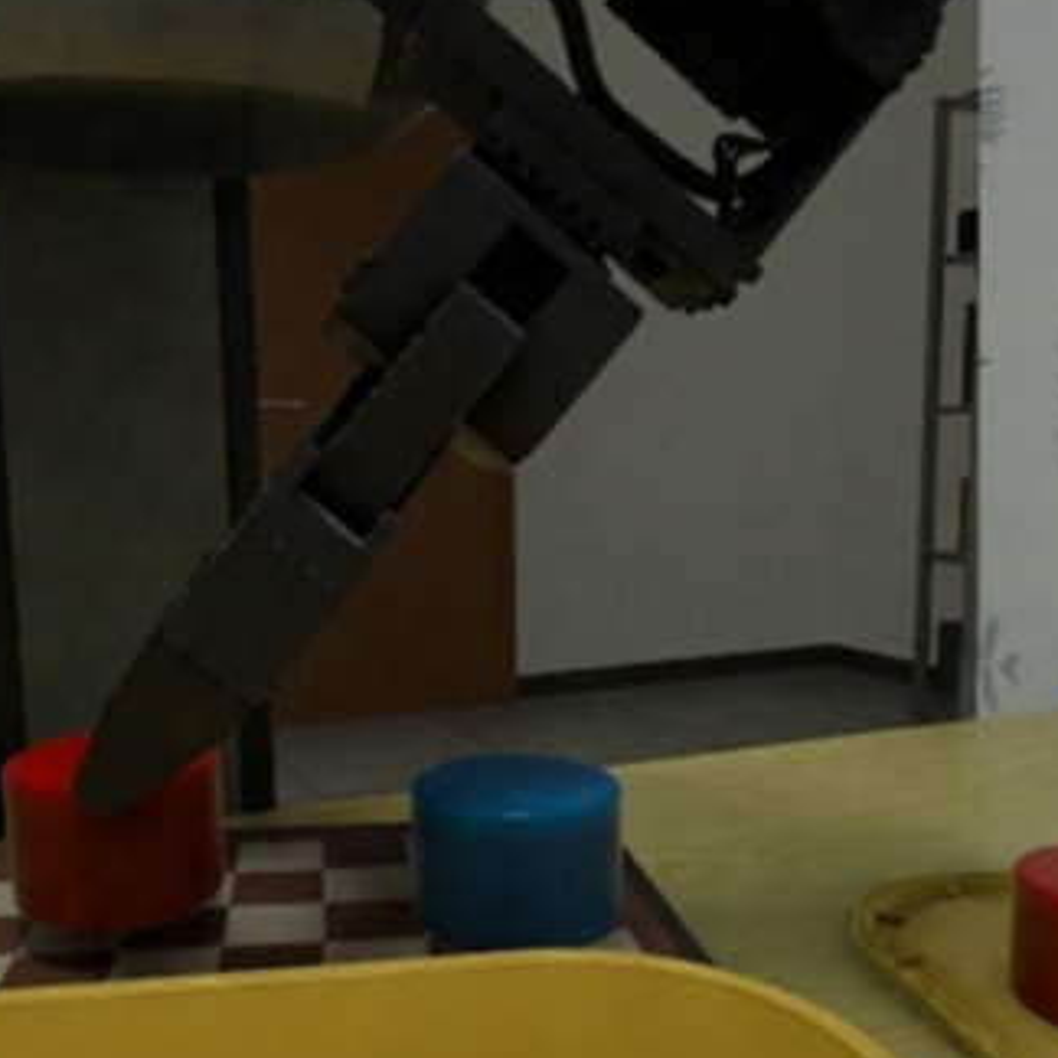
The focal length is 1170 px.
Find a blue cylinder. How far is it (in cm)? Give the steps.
Pixel: (511, 847)
Edges: (411, 853), (619, 853)
Size in the image = 619 - 411 = 208 px
True size ≈ 5.2 cm
Distance = focal length · true size / size in the image = 1170 · 5.2 / 208 = 29.2 cm
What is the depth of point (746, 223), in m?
0.292
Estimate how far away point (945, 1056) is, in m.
0.309
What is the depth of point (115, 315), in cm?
55.4
